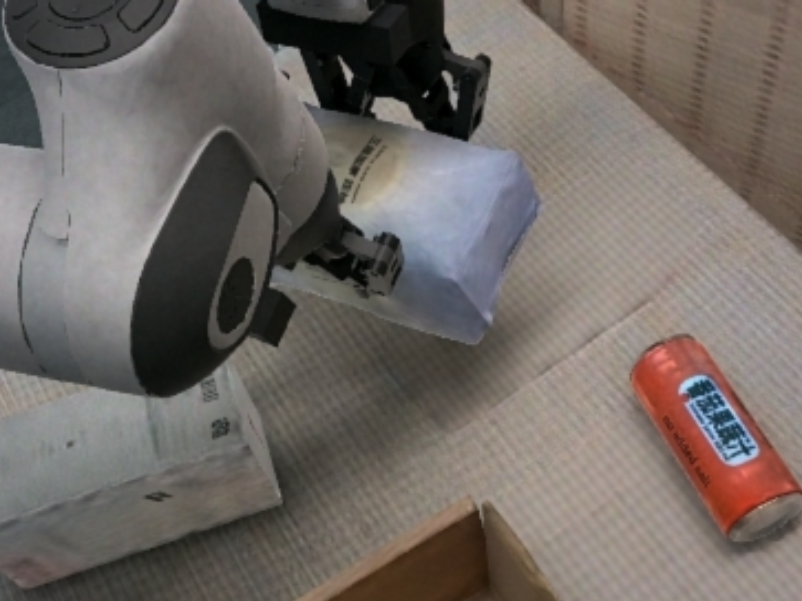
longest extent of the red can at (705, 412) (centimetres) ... 15
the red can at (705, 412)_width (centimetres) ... 6
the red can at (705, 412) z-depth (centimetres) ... 71
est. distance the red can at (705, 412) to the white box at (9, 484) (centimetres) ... 48
